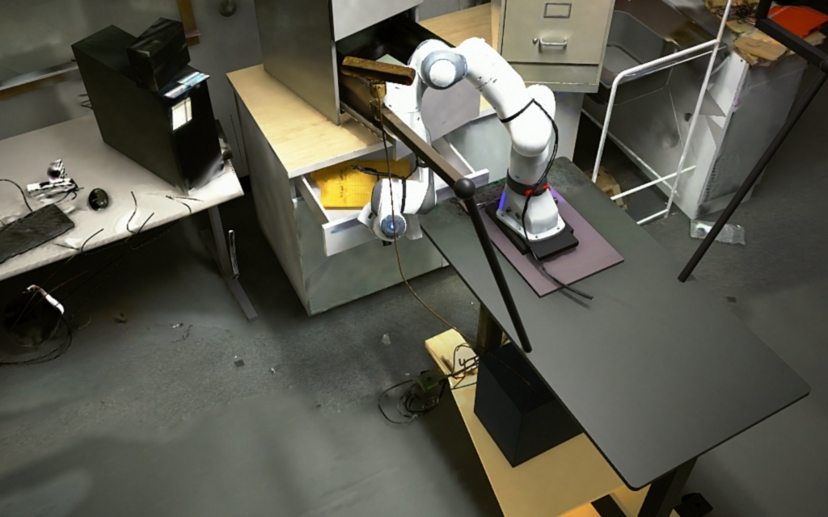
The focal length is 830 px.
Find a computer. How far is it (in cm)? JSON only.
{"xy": [179, 129], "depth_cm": 273.4}
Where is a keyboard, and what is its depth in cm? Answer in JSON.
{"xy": [30, 224], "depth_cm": 280.2}
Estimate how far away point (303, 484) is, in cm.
292.5
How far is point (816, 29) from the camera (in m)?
3.30
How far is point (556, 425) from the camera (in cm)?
277.9
